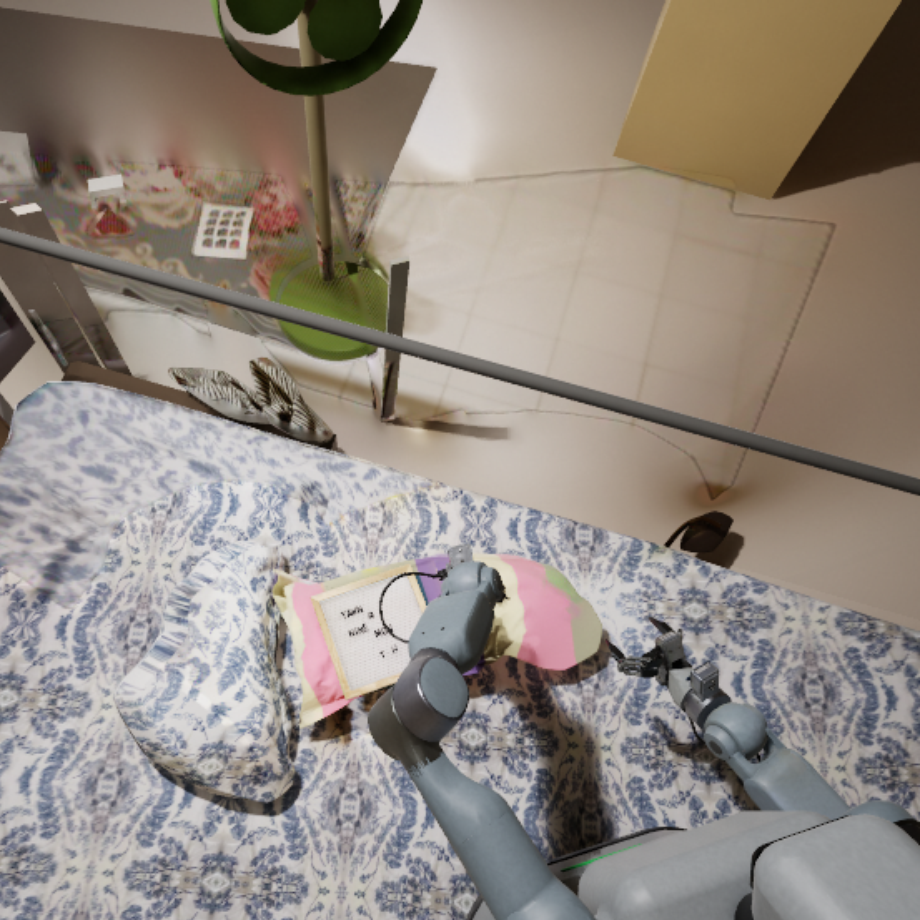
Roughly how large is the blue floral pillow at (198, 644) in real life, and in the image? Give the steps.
Physical size: about 47.7 cm
Edge pixels: (195, 565), (206, 791)
Size in pixels = sqrt((206 - 195)^2 + (791 - 565)^2) = 226 px
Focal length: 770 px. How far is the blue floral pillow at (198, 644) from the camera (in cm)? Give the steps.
Depth = focal length * physical size / size in pixels = 770 * 47.7 / 226 = 162.5 cm
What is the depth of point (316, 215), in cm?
203.3
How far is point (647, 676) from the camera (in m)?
1.448
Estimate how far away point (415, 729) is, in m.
0.953
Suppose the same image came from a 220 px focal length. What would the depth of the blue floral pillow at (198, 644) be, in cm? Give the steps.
Depth = focal length * physical size / size in pixels = 220 * 47.7 / 226 = 46.4 cm
